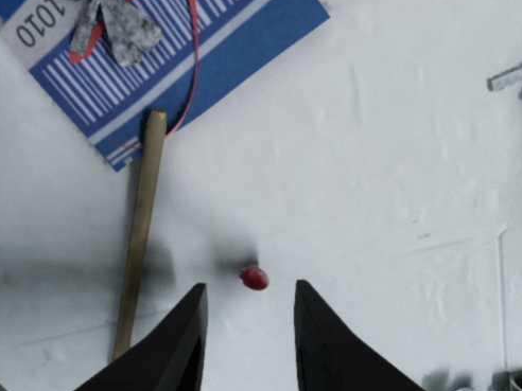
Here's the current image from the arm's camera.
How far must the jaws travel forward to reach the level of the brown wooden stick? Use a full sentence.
Moving straight along its axis, the tool tip reaches the level of the brown wooden stick after 1.2cm.
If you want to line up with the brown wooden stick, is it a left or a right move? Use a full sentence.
With the gripper as reference, the brown wooden stick sits to the left.
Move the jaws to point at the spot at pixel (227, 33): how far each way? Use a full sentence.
In the wrist camera view, aligning the jaws with the spot at pixel (227, 33) takes a move of 0.6cm left and 7.3cm up.
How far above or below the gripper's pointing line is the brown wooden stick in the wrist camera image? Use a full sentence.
Seen from the wrist camera, the brown wooden stick sits off the gripper axis vertically, at 3.5cm down.
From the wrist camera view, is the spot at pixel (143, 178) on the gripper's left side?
yes
